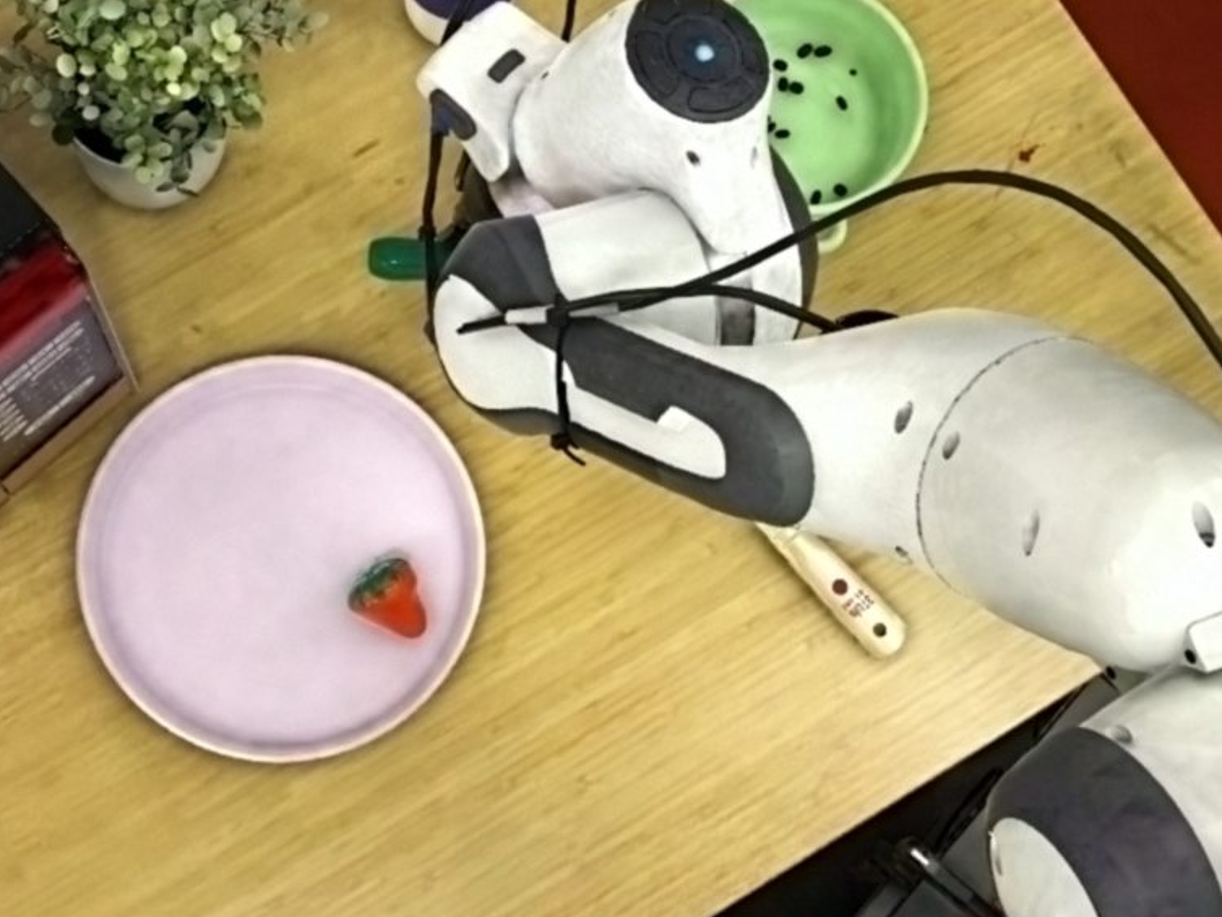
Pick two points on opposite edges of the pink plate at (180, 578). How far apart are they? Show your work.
Real size ~ 24.6 cm
Edges: (76, 559), (484, 559)
Size in pixels = 484 - 76 = 408 px
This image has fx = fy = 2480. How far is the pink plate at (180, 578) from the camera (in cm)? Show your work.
Depth = focal length * real size / size in pixels = 2480 * 24.6 / 408 = 149.5 cm
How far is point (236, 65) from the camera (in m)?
1.373
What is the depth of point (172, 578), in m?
1.505
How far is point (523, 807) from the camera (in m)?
1.485
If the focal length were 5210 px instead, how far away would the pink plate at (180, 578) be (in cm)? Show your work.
Depth = focal length * real size / size in pixels = 5210 * 24.6 / 408 = 314.1 cm
